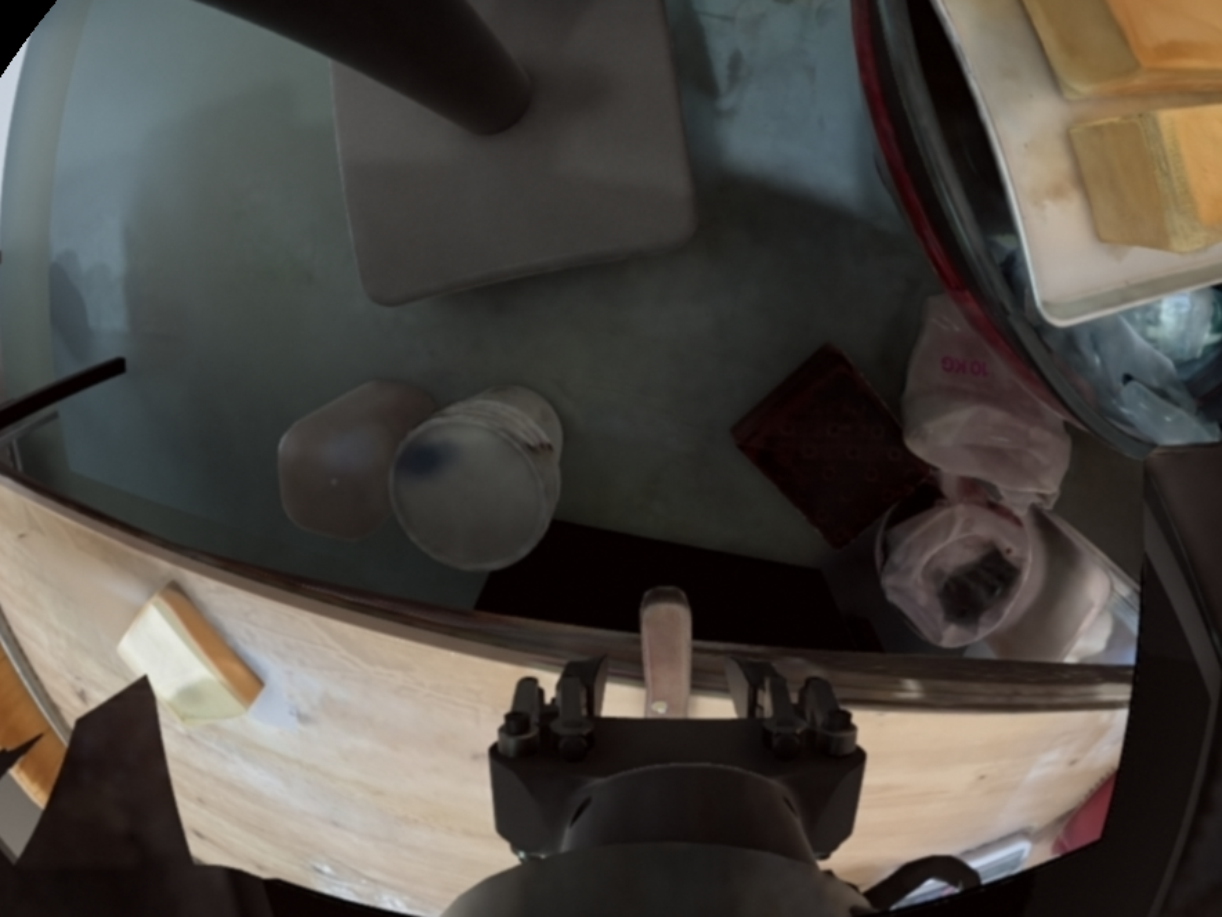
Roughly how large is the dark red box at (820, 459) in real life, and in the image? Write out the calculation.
Real size ≈ 28.8 cm
Opposite edges: (782, 494), (883, 403)
Apparent size = sqrt((883 - 782)^2 + (494 - 403)^2) = 136 px
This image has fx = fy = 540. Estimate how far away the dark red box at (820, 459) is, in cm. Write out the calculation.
Distance = focal length * real size / apparent size = 540 * 28.8 / 136 = 114.4 cm
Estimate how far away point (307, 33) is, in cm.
22.9
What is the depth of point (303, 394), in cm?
108.7
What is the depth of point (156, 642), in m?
0.23
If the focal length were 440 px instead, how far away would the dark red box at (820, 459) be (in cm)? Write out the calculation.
Distance = focal length * real size / apparent size = 440 * 28.8 / 136 = 93.2 cm
